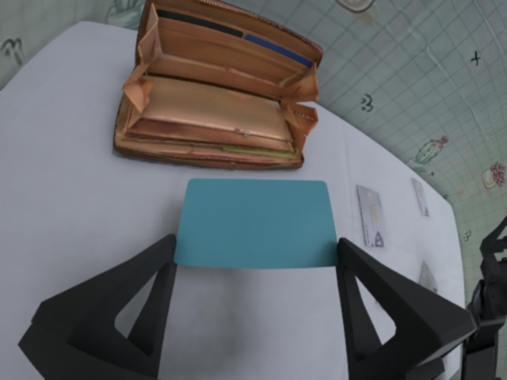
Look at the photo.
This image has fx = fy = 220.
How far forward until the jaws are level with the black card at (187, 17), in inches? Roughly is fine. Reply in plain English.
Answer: Counting only the direction the gripper points, the black card at (187, 17) is ahead of the jaw tips by 5 in.
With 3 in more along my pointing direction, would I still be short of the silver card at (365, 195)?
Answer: yes
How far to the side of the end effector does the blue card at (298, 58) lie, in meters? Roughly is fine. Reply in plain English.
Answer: Laterally, the blue card at (298, 58) lies away from the gripper tips by 0.04 m to the right.
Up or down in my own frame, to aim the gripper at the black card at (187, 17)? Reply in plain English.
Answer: In the end effector's frame, pointing straight at the black card at (187, 17) requires the gripper to move up.
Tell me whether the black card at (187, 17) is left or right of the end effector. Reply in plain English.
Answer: In the photo, the black card at (187, 17) is found to the left of the gripper.
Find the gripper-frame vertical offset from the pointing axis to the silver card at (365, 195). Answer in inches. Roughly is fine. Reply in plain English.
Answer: The TCP, moving up or down in the end effector's frame to center on the silver card at (365, 195), needs to go 3 in down.
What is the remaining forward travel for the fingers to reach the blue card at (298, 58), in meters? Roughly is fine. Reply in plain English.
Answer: Along the gripper's pointing direction, the blue card at (298, 58) lies ahead of the fingertips by 0.17 m.
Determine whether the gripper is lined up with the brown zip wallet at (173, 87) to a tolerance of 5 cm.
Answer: no
